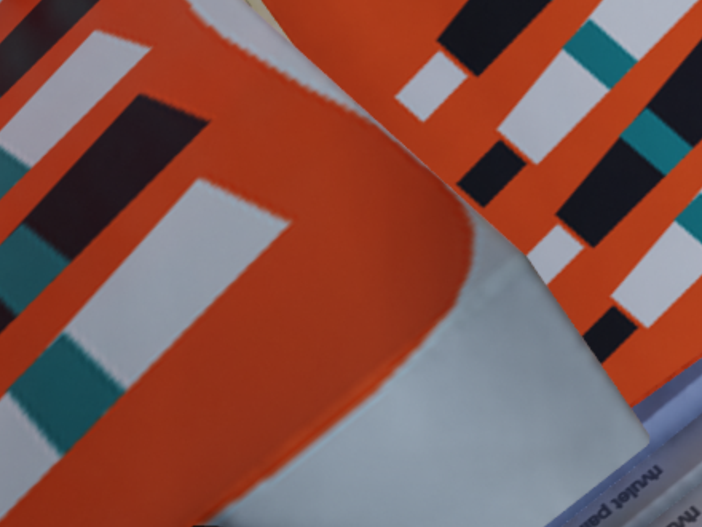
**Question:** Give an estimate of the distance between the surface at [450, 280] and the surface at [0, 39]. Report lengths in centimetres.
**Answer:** 13.0

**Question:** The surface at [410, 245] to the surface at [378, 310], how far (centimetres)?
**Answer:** 0.8

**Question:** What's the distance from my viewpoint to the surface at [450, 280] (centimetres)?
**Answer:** 11.1

